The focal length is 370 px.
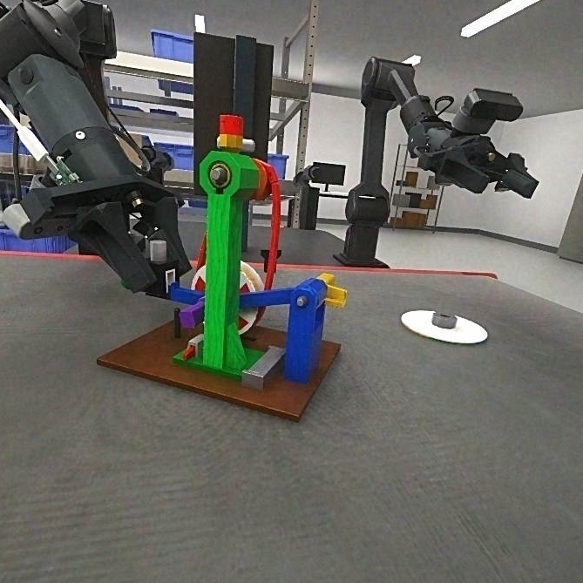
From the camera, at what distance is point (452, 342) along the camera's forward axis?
0.420m

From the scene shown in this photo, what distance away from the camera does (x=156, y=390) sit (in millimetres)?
285

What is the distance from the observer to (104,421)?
246 mm

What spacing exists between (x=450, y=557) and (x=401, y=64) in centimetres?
88.7

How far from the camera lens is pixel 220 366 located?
29.8 centimetres

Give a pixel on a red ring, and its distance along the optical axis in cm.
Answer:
(276, 220), 31.3 cm

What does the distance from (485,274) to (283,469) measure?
788mm

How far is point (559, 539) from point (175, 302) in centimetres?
42.5

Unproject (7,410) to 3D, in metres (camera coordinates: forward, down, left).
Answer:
(0.248, 0.080, 0.189)

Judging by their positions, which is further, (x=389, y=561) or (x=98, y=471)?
(x=98, y=471)

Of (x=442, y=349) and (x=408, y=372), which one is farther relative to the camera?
(x=442, y=349)

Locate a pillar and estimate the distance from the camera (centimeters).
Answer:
[227,266], 27.8 centimeters

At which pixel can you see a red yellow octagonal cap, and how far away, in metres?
(233, 141), 0.265 metres

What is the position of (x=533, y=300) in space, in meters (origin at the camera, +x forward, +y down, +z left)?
(0.639, 0.016, -0.424)

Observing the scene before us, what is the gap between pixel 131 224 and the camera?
1.225 meters

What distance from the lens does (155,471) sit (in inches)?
8.19

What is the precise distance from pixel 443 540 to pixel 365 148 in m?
0.843

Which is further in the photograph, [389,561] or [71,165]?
[71,165]

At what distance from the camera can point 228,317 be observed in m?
0.294

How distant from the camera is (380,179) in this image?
0.884m

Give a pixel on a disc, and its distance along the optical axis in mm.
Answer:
(457, 328), 459 mm
